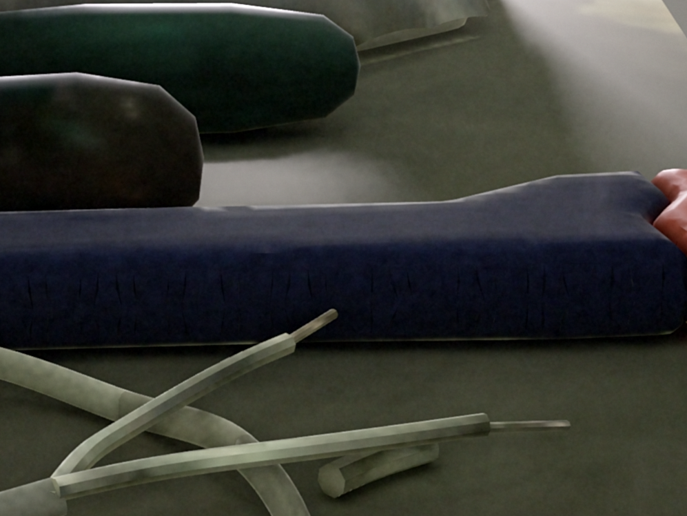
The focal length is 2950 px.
Of the point at (144, 107) and the white wire @ (4, 514), the more distant from the viewpoint is the point at (144, 107).
The range from the camera to the point at (302, 85) is 58 cm.
Measured from the camera, the point at (207, 329) is 48 cm away.
